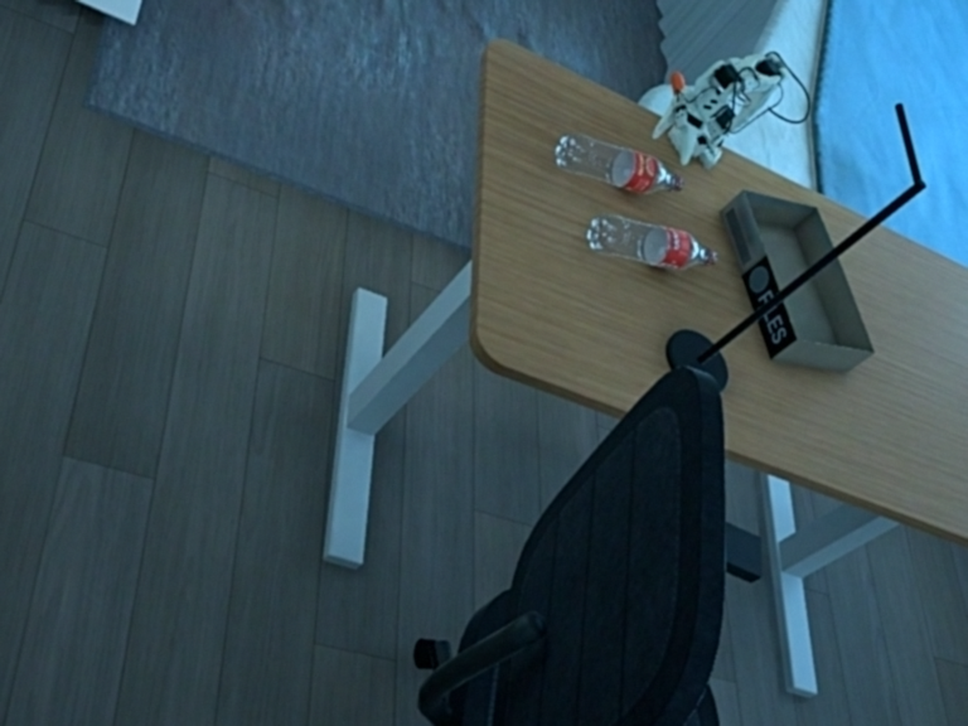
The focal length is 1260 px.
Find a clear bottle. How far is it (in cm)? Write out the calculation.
Position in the image: (629, 175)
Endpoints: (614, 185), (625, 148)
Span in the image = √((625 − 614)² + (185 − 148)²) = 39 px
Physical span ≈ 6.2 cm
Depth = focal length × physical span ÷ span in the image = 1260 × 6.2 ÷ 39 = 200.3 cm
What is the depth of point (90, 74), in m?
2.644
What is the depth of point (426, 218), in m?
2.952
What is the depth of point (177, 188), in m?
2.610
